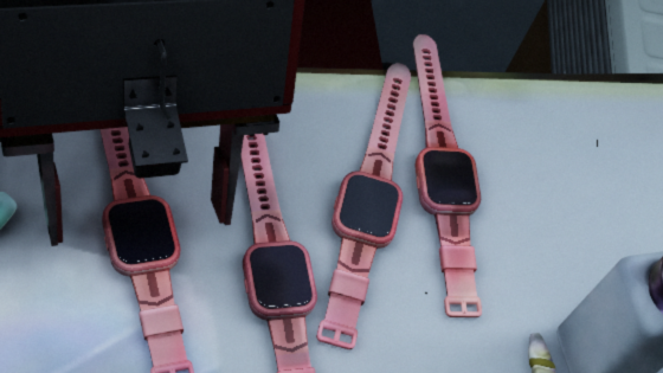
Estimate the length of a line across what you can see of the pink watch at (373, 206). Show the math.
Physical size: about 4.5 cm
Opposite edges: (336, 198), (399, 212)
Size in pixels = sqrt((399 - 336)^2 + (212 - 198)^2) = 65 px
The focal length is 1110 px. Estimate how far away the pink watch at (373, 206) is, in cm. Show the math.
Distance = focal length * physical size / size in pixels = 1110 * 4.5 / 65 = 76.8 cm
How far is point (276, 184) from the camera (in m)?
0.767
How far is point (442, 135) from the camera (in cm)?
81.2
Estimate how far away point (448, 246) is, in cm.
76.4
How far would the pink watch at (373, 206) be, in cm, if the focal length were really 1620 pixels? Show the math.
Distance = focal length * physical size / size in pixels = 1620 * 4.5 / 65 = 112.2 cm
